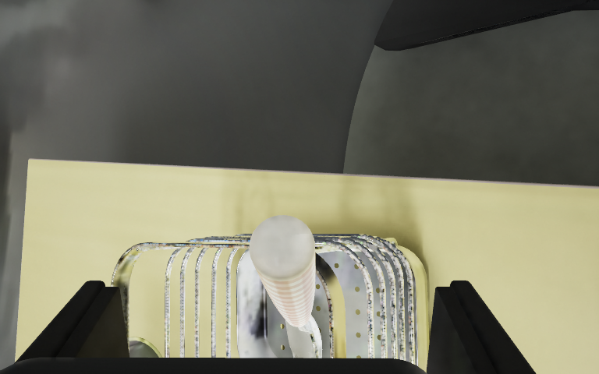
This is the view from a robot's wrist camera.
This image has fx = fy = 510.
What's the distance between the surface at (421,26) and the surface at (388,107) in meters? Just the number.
0.169
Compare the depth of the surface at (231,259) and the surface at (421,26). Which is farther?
surface at (421,26)
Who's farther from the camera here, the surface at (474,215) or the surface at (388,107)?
surface at (388,107)
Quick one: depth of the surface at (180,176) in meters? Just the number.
0.328
